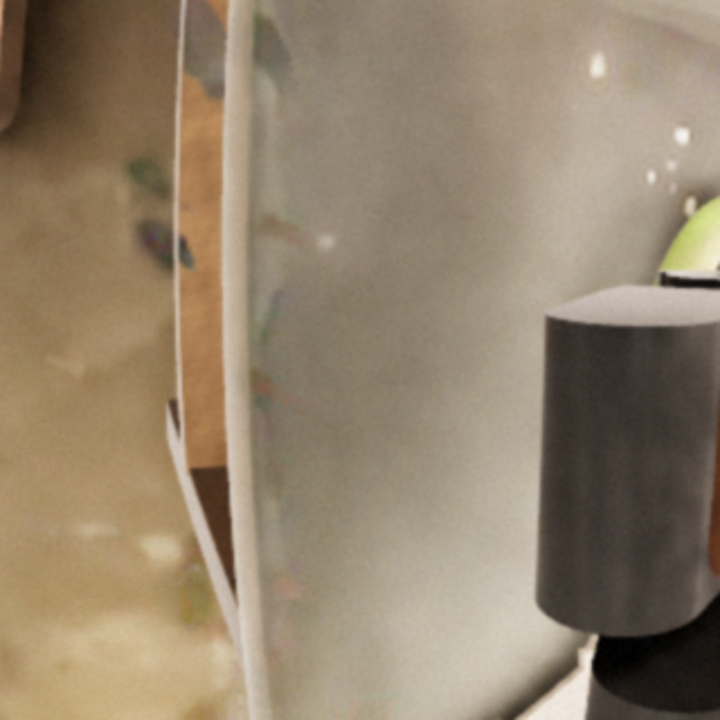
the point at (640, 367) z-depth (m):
0.045
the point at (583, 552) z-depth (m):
0.048
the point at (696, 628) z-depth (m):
0.055
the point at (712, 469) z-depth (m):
0.047
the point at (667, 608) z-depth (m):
0.047
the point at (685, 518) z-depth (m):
0.046
